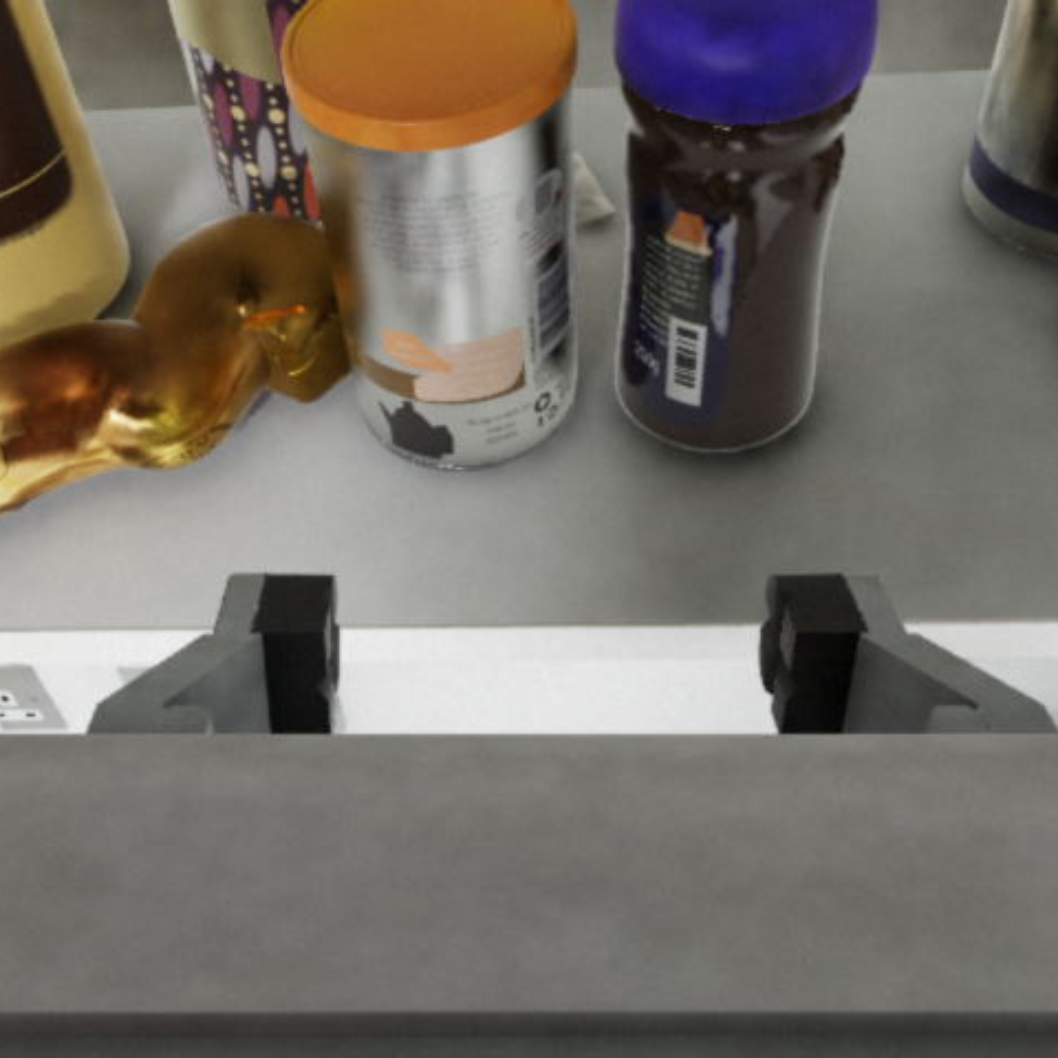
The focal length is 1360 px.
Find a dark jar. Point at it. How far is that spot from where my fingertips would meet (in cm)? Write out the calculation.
Where the fingertips would meet: pixel (550, 609), depth: about 19.6 cm
Dark jar: pixel (746, 241), depth: about 35.6 cm
Ahead = object depth - fingertip depth = 35.6 - 19.6 = 16.0 cm
Right of the fingertips: about 6.2 cm
Down from the fingertips: about -8.7 cm
Straight-line distance = sqrt(ahead^2 + right^2 + down^2) = sqrt(16.0^2 + 6.2^2 + (-8.7)^2) = 19.2 cm
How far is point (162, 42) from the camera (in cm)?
54.2
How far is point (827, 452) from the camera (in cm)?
42.1
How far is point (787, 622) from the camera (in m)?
0.180
